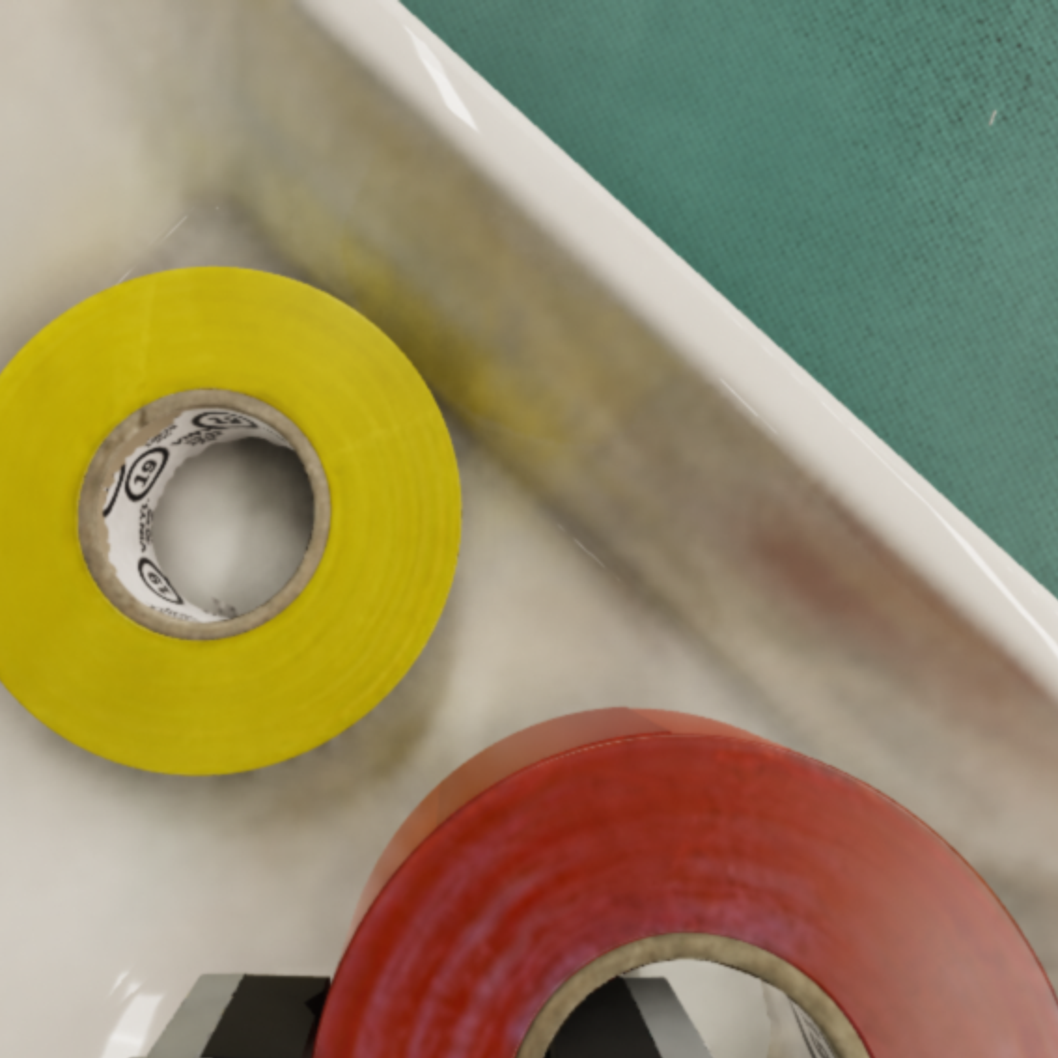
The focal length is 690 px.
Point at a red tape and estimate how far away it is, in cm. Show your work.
Pixel: (870, 937)
Edges: (362, 890), (992, 890)
Span in pixels = 992 - 362 = 630 px
Real span ≈ 6.2 cm
Distance from the camera = focal length * real span / span in pixels = 690 * 6.2 / 630 = 6.8 cm
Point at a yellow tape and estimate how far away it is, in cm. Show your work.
Pixel: (62, 459)
Edges: (92, 296), (317, 746)
Span in pixels = sqrt((317 - 92)^2 + (746 - 296)^2) = 503 px
Real span ≈ 7.4 cm
Distance from the camera = focal length * real span / span in pixels = 690 * 7.4 / 503 = 10.2 cm
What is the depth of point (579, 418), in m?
0.099
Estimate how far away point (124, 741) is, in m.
0.097
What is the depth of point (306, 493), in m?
0.120
